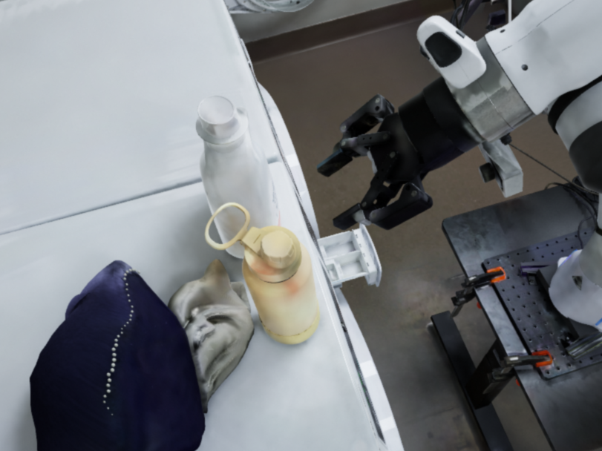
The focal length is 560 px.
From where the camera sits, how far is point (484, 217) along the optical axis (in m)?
1.406

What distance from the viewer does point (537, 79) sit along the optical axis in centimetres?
47.7

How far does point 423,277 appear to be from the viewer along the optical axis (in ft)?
7.059

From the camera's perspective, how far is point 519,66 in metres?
0.476

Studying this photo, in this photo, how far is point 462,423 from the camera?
1.858 metres

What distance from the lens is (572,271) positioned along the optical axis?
1.146 m

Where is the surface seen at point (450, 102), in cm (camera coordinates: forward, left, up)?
(51.1, -13.7, 11.2)

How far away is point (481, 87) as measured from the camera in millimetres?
490

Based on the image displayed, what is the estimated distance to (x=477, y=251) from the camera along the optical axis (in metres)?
1.357

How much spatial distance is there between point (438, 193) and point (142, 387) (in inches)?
72.42

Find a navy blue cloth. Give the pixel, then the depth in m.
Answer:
(123, 395), 0.700 m

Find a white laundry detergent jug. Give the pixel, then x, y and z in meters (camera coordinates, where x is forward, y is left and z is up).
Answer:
(246,165), at (0.778, 0.076, 0.083)

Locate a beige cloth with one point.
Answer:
(212, 337)

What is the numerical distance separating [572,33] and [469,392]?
5.151 ft

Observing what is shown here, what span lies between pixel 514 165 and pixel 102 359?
0.547 meters

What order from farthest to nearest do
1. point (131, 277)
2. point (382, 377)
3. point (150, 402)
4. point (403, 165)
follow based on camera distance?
point (382, 377), point (131, 277), point (150, 402), point (403, 165)

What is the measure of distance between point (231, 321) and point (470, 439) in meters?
1.300

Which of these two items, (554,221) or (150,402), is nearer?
(150,402)

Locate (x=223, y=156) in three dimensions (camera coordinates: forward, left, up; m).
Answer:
(0.771, 0.106, 0.095)

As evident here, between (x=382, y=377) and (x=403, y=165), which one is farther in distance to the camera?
(x=382, y=377)
